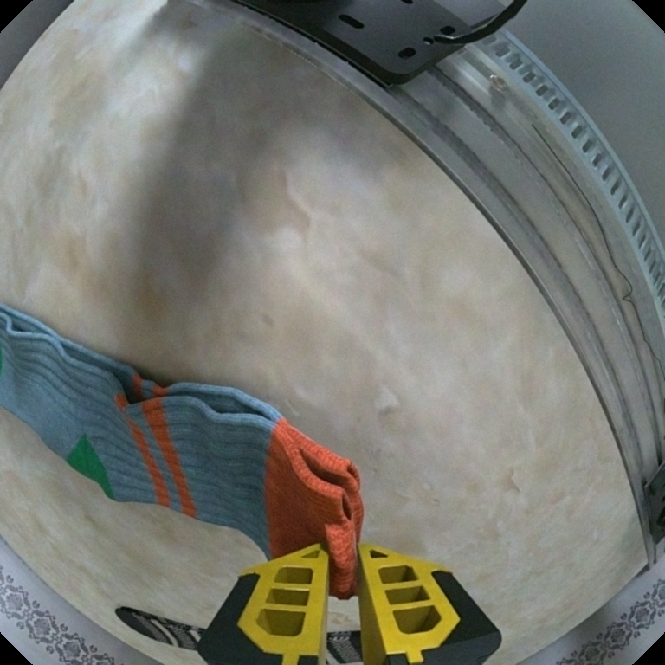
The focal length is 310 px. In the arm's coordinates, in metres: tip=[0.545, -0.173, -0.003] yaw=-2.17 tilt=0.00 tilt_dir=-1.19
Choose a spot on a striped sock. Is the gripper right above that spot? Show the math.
Striped sock: pixel (138, 623)
Going straight down, the gripper lands at: (339, 466)
Offset right in the picture ≈ -0.237 m
Offset up in the picture ≈ -0.278 m
Picture right, in the arm's axes = (cos(yaw), sin(yaw)) = (cos(-2.17), sin(-2.17)) = (-0.564, -0.826)
Picture up, in the arm's axes = (-sin(yaw), cos(yaw)) = (0.826, -0.564)
Move = offset right · picture right + offset up · picture up = -0.237 · (-0.564, -0.826) + (-0.278) · (0.826, -0.564) = (-0.096, 0.353) m
New position = tip + move = (0.545, -0.173) + (-0.096, 0.353) = (0.449, 0.180) m
Length of the move = √((-0.096)² + 0.353²) = 0.366 m
Lined up (within 0.02 m)? 0.366 ≥ 0.02, so no
